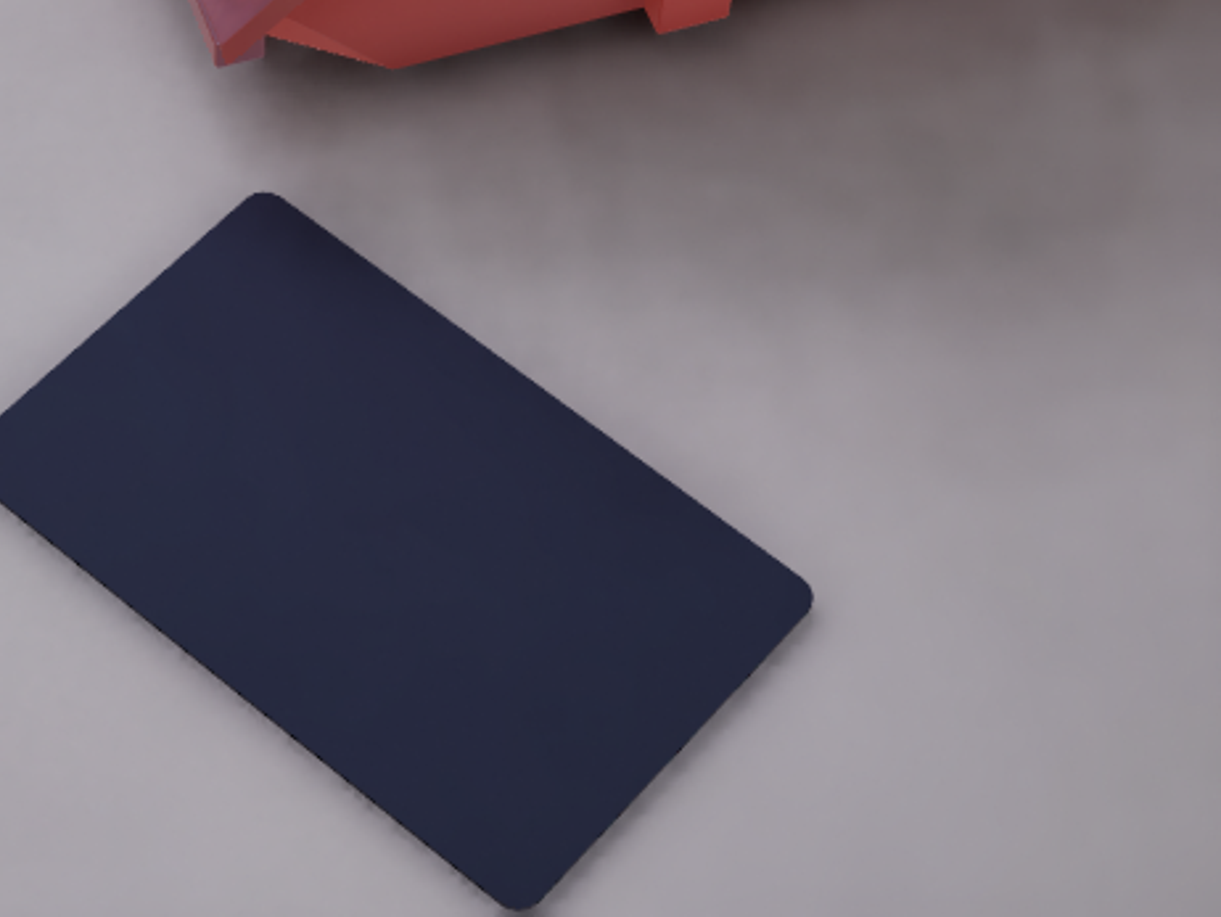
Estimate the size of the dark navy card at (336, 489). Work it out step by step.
Real size ≈ 8.5 cm
Edge pixels: (116, 312), (671, 758)
Size in the image = √((671 - 116)² + (758 - 312)²) = 712 px
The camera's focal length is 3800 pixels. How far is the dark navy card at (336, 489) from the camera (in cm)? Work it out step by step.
Distance = focal length × real size / size in the image = 3800 × 8.5 / 712 = 45.4 cm
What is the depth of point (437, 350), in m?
0.451
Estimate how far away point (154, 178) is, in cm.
46.8
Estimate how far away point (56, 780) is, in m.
0.416
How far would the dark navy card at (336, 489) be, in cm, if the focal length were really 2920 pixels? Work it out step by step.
Distance = focal length × real size / size in the image = 2920 × 8.5 / 712 = 34.9 cm
